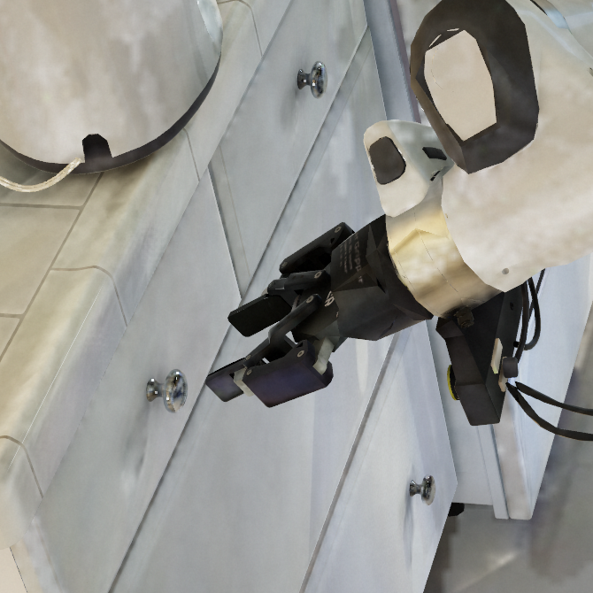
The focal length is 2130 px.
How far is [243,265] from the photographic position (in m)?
1.670

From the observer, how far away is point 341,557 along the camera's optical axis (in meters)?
1.936

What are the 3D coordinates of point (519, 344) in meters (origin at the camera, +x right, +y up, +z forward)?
(0.145, -0.031, 1.389)

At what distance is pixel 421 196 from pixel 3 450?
0.987 feet

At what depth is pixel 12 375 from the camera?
4.378 ft

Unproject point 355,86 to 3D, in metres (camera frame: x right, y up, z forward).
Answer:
(0.053, 0.188, 1.900)

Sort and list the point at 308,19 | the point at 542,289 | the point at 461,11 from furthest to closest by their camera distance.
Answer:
the point at 542,289 → the point at 308,19 → the point at 461,11

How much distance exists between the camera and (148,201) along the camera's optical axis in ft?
4.769

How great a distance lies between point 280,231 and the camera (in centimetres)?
174.4

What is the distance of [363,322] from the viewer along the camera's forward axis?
136.5 cm

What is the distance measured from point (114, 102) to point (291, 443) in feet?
1.471

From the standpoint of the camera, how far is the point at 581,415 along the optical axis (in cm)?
252.2

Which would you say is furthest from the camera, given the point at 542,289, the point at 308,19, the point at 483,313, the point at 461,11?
the point at 542,289

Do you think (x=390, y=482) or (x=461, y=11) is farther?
(x=390, y=482)

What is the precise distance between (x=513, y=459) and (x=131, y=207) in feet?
3.130

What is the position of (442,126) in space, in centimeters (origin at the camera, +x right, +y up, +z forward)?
(8.9, 10.4, 129.4)

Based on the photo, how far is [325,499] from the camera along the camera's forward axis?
1.889 meters

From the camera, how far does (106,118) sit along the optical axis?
1.449 m

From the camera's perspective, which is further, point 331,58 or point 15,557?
point 331,58

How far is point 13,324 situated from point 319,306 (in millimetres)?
199

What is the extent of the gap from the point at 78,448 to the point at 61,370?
7.7cm

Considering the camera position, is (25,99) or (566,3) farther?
(25,99)

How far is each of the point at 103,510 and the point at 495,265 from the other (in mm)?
327
